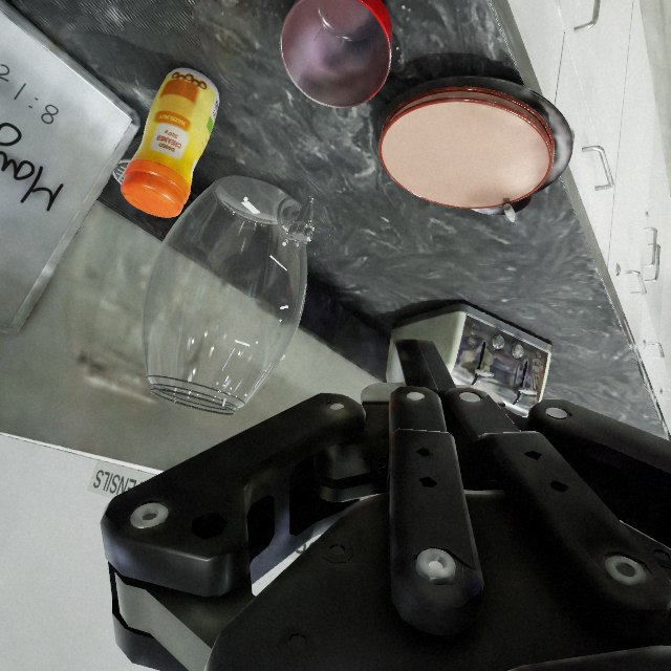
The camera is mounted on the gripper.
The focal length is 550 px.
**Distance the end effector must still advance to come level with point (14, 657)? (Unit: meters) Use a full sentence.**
The fingertips would come level with point (14, 657) after a forward move of 0.050 m.

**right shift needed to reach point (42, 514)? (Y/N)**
N

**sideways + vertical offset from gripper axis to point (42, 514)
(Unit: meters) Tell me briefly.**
Shift 0.188 m left and 0.137 m down.

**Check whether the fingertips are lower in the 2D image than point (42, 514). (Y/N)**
N.

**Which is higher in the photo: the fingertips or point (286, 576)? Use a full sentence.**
In the photo, the fingertips appear higher than point (286, 576).

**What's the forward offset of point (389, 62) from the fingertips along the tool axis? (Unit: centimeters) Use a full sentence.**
Moving straight along its axis, the tool tip reaches the level of point (389, 62) after 41.2 cm.

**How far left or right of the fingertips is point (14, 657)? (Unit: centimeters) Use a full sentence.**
The left-right offset of point (14, 657) with respect to the end effector is 18.7 cm left.

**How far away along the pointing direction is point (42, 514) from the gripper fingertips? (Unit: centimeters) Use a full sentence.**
Along the tool axis, point (42, 514) sits beyond the tool tip by 10.3 cm.

